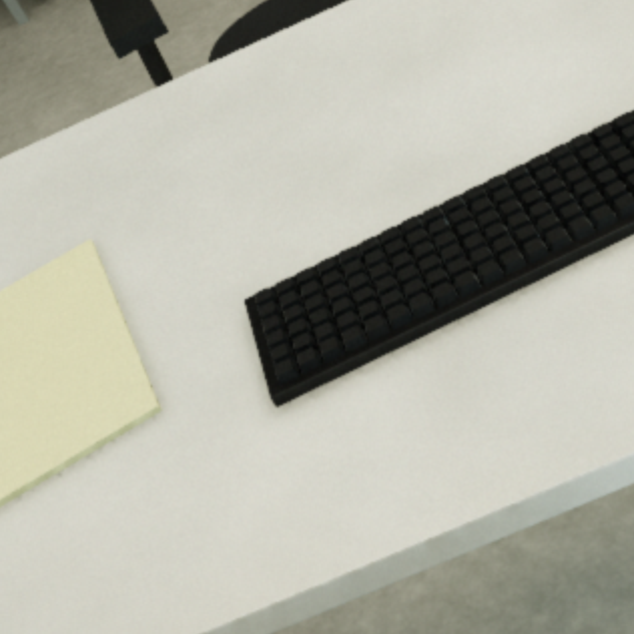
Between point [93, 217] and the computer keyboard at pixel [530, 223], the lens is nearest to the computer keyboard at pixel [530, 223].
Between point [261, 600] and point [326, 322], the more distant from the lens is point [326, 322].
Point [295, 139] lies at roughly 131.0 centimetres from the camera.
In this image, the depth of point [197, 305] is roughly 118.3 centimetres.
